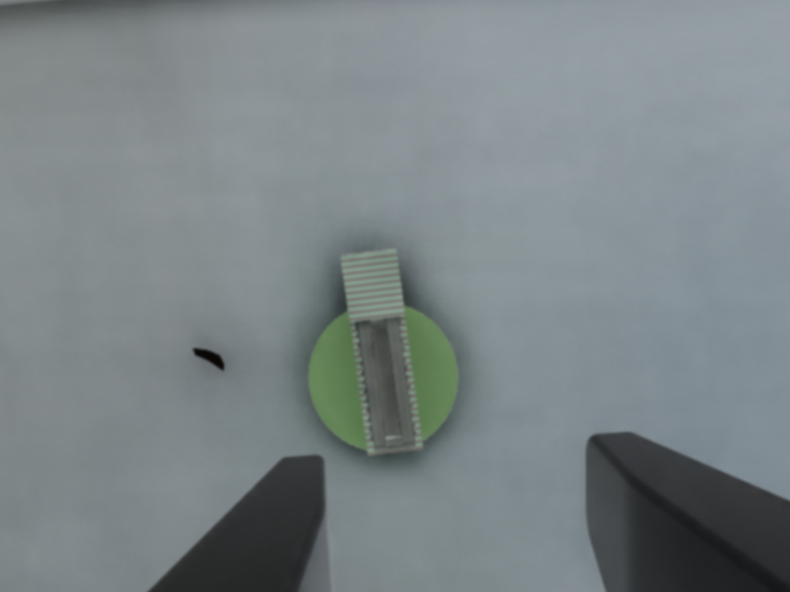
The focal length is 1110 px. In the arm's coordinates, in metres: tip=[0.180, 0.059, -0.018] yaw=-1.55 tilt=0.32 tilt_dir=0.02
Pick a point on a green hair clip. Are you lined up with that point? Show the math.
Green hair clip: pixel (374, 370)
Going straight down, the gripper lands at: (400, 407)
Offset right in the image: about -0.004 m
Offset up in the image: about 0.006 m
Image right, in the arm's axes = (cos(yaw), sin(yaw)) = (cos(-1.55), sin(-1.55)) = (0.021, -1.000)
Image up, in the arm's axes = (-sin(yaw), cos(yaw)) = (1.000, 0.021)
Move = offset right * image right + offset up * image up = -0.004 * (0.021, -1.000) + 0.006 * (1.000, 0.021) = (0.006, 0.004) m
Goal = tip + move = (0.180, 0.059) + (0.006, 0.004) = (0.186, 0.063) m
Distance to move = sqrt(0.006^2 + 0.004^2) = 0.007 m
Lined up (within 0.02 m)? 0.007 < 0.02, so yes
